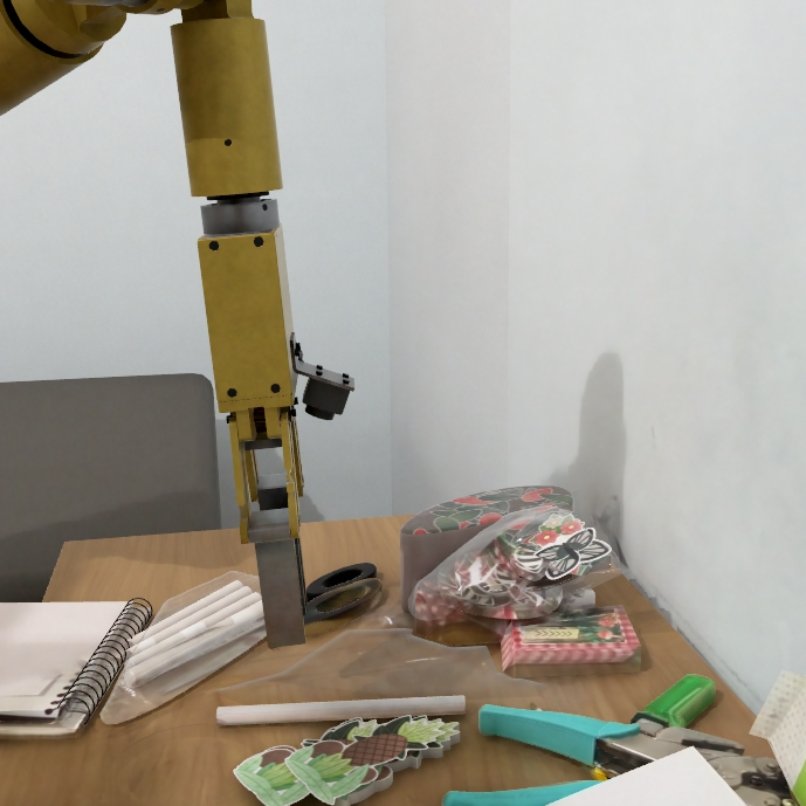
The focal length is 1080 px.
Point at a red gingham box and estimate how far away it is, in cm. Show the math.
Position in the image: (545, 643)
Edges: (500, 647), (637, 638)
Size in pixels = sqrt((637 - 500)**2 + (647 - 638)**2) = 137 px
Physical size ~ 9.4 cm
Distance from the camera = focal length * physical size / size in pixels = 1080 * 9.4 / 137 = 74.1 cm
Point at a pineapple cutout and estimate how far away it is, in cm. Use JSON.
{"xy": [331, 764], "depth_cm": 59.8}
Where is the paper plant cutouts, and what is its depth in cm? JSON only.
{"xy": [417, 756], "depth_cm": 61.3}
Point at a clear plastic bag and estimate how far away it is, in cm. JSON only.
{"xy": [146, 682], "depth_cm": 68.3}
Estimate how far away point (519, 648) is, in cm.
71.4
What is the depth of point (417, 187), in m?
1.771
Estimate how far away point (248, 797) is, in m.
0.586
